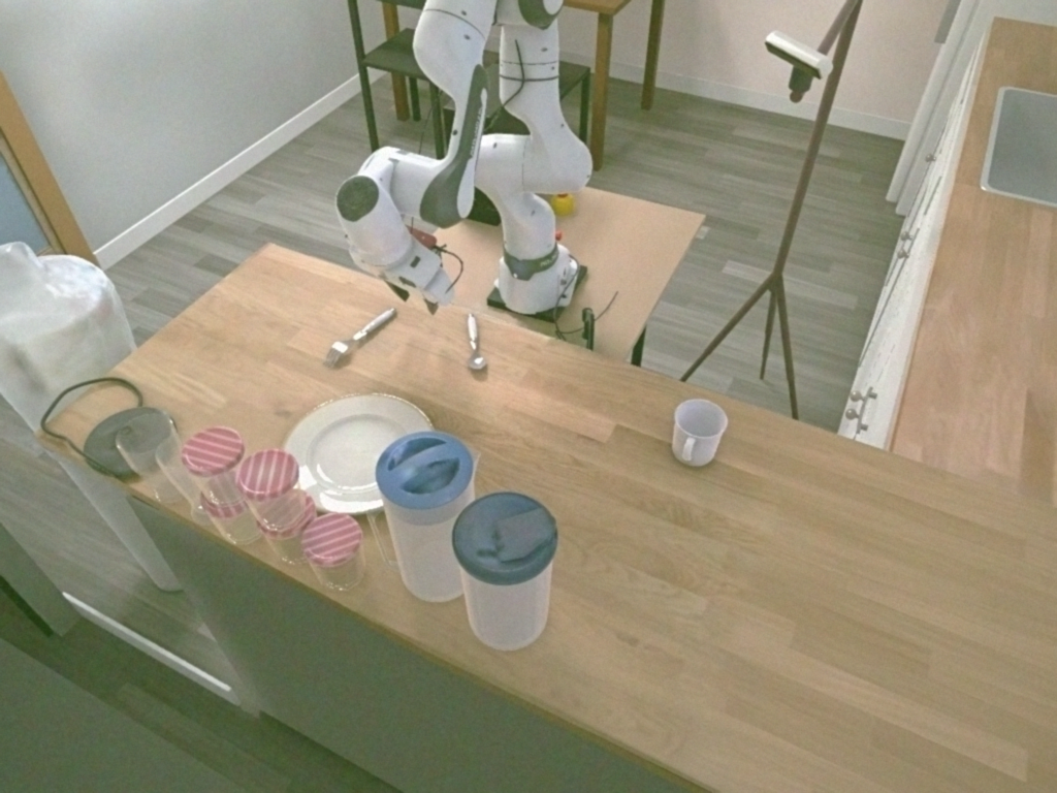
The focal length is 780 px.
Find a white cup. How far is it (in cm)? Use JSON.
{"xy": [697, 432], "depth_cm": 132.6}
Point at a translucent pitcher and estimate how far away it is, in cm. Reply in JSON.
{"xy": [428, 545], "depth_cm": 100.4}
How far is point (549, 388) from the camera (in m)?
1.415
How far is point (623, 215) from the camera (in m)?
2.031
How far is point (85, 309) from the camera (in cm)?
149.1
